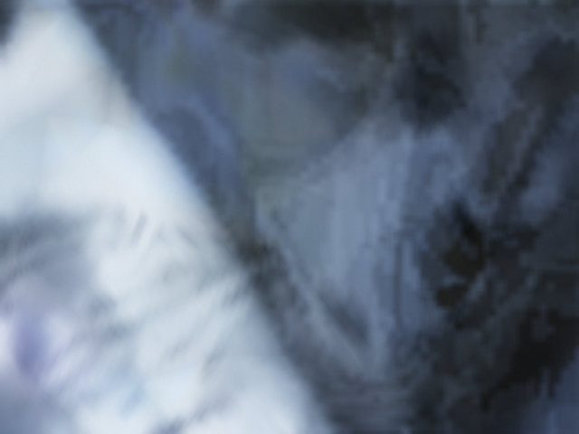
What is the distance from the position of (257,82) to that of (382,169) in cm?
6.1

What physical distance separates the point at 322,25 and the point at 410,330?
11.9 centimetres

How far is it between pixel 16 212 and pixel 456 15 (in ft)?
0.62

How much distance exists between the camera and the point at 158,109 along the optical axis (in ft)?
1.37

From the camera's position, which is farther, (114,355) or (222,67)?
(222,67)

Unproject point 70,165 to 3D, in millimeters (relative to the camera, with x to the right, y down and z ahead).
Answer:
(-88, -21, 417)

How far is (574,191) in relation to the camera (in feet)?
1.38

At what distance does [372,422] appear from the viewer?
384 mm

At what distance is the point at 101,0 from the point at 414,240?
0.551 ft

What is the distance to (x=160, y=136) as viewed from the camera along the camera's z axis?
0.41 meters

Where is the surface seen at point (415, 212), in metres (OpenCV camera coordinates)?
(0.047, -0.002, 0.385)

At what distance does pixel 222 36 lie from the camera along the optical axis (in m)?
0.41

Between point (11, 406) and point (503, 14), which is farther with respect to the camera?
point (503, 14)

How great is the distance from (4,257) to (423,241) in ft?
0.53

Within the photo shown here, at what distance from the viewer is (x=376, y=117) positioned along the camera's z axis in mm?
375

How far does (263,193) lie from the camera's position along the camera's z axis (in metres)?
0.39

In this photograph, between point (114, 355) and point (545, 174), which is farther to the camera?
point (545, 174)

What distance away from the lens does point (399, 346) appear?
391 mm

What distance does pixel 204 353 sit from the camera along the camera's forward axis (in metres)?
0.38

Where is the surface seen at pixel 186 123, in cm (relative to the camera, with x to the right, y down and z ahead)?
(-4.1, -3.7, 41.1)

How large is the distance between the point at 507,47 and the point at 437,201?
70mm
